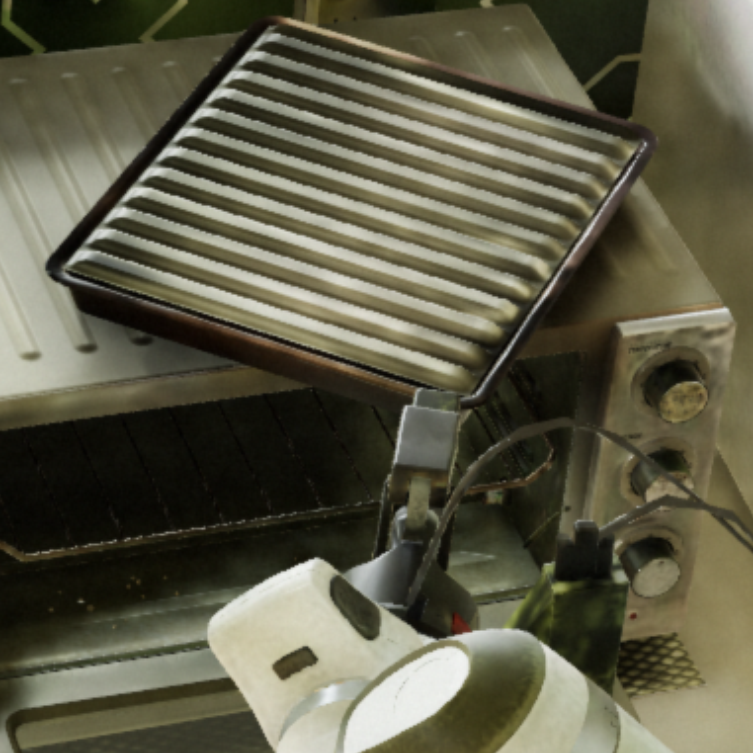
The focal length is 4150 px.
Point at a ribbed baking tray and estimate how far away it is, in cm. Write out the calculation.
Position in the image: (295, 212)
Edge pixels: (142, 148), (566, 284)
Size in the image = sqrt((566 - 142)**2 + (284 - 148)**2) = 445 px
Actual size ~ 23.9 cm
Distance = focal length * actual size / size in the image = 4150 * 23.9 / 445 = 222.9 cm
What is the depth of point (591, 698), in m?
1.738
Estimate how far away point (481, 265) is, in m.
2.124
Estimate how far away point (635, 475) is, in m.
2.206
